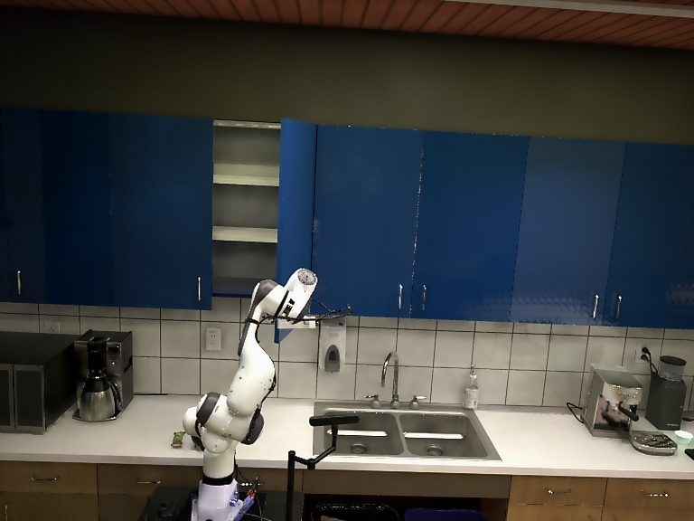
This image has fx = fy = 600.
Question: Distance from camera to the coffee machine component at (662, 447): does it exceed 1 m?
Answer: Yes.

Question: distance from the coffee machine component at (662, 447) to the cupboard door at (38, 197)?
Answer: 2.98 m.

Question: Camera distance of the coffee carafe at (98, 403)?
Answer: 2.76 m.

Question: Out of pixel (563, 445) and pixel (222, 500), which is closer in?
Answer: Pixel (222, 500).

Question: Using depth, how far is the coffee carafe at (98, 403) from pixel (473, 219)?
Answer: 1.90 m.

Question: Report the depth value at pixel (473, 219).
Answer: 2.63 m.

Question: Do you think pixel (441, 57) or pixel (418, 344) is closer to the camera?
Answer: Pixel (441, 57).

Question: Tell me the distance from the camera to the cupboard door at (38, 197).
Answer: 2.54 m.

